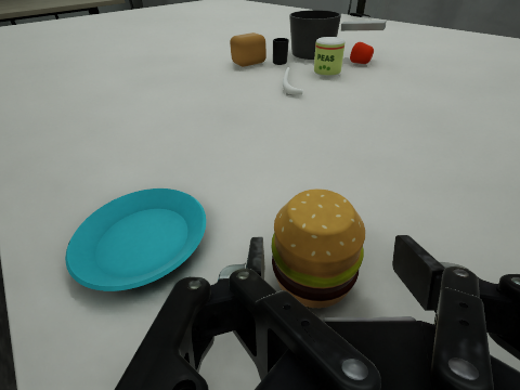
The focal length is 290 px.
offset from gripper axis to the black cup at (280, 47): Left: 1.5 centimeters, then up: 18.3 centimeters.
left or right from the gripper to the blue dish at (103, 259): Left.
gap fingertips the point at (151, 114): 32.1 centimeters.
the green can at (329, 63) left/right of gripper: Right.
distance camera to the green can at (329, 63): 46.3 centimeters.
end-effector offset to the point at (105, 277): Left: 13.8 centimeters, then down: 2.8 centimeters, then forward: 0.7 centimeters.
the point at (250, 81) alignment move from the gripper axis: Left: 6.4 centimeters, then up: 12.0 centimeters.
the blue dish at (103, 259) offset from the gripper tips along pointing direction: 2.5 centimeters.
